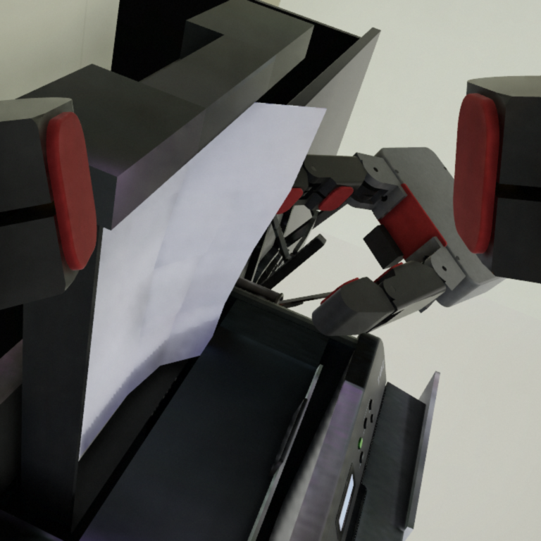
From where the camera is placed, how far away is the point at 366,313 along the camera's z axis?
19.24 inches

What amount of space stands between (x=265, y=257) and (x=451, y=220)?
24.74 inches

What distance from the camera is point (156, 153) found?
273 millimetres

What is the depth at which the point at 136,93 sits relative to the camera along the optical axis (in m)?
0.306

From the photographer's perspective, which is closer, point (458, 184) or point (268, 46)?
point (458, 184)

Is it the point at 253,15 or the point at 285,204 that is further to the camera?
the point at 285,204

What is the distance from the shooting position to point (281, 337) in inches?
24.32

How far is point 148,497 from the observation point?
45.1 cm

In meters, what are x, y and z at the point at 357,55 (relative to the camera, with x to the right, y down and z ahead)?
(0.195, -0.483, 1.401)

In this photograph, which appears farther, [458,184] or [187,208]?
[187,208]

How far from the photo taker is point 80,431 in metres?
0.405

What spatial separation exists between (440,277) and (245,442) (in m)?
0.233

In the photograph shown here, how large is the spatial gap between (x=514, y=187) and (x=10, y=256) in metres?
0.108

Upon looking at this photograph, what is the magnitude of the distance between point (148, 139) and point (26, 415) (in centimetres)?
23.3

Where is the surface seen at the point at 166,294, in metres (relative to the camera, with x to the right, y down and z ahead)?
(-0.089, 0.021, 0.534)

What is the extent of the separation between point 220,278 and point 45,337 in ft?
0.756

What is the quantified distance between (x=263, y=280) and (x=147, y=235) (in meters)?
0.834

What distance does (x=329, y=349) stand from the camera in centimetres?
64.3

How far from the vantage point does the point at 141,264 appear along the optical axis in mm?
460

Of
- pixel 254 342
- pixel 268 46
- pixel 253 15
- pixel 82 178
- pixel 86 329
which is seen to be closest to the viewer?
pixel 82 178

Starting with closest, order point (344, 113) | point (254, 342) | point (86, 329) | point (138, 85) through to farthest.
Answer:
point (138, 85), point (86, 329), point (254, 342), point (344, 113)

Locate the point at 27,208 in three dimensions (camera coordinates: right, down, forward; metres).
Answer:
(-0.054, -0.014, 0.138)

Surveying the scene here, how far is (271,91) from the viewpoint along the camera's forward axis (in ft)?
5.890
